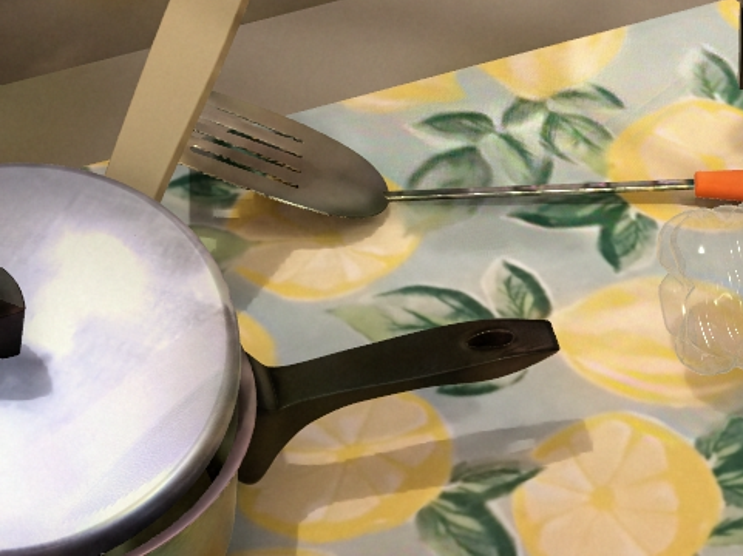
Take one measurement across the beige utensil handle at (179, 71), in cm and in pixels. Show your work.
Physical span ≈ 2.7 cm
Endpoints: (146, 58), (214, 86)
Span in the image = √((214 − 146)² + (86 − 58)²) = 74 px
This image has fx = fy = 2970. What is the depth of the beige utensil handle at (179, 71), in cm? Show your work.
Depth = focal length × physical span / span in the image = 2970 × 2.7 / 74 = 108.4 cm
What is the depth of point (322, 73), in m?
2.422
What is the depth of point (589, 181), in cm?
117.8
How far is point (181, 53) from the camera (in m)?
1.077
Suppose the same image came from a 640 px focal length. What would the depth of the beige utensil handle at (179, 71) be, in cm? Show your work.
Depth = focal length × physical span / span in the image = 640 × 2.7 / 74 = 23.4 cm
